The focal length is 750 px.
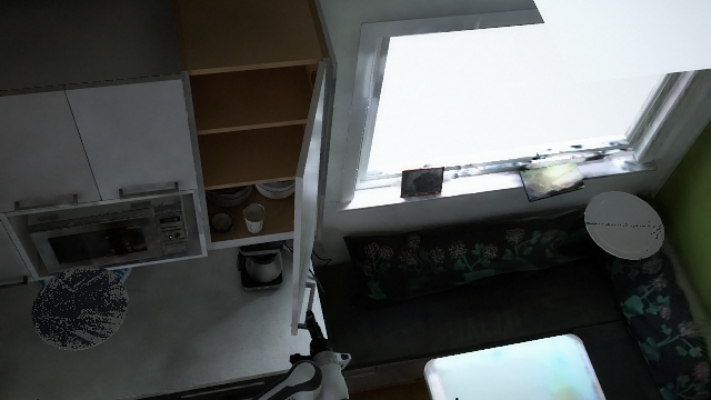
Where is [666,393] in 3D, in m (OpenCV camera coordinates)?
(1.412, 0.882, 3.424)

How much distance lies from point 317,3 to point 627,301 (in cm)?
231.4

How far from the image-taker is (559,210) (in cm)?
379.2

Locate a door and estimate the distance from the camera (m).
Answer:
(154, 126), 2.065 m

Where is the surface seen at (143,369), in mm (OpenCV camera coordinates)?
(-829, 664, 2951)

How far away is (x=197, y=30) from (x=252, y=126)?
1.062 feet

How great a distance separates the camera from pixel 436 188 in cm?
332.2

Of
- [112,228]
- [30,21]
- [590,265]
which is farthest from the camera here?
[590,265]

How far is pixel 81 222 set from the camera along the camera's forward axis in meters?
2.389

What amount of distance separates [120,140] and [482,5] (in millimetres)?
1238

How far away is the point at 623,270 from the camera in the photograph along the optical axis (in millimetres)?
3677

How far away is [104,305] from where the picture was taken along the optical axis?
4.544ft

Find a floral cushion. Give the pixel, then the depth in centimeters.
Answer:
(419, 269), 354.4 centimeters

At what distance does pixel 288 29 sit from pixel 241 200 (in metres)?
0.841

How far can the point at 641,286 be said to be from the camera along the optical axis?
141.92 inches

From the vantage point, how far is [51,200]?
223.6cm

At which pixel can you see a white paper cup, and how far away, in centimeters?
(258, 216), 270.7 centimeters

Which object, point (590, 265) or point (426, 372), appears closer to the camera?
point (426, 372)

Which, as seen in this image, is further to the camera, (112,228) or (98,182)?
(112,228)

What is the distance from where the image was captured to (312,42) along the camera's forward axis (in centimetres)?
205.6
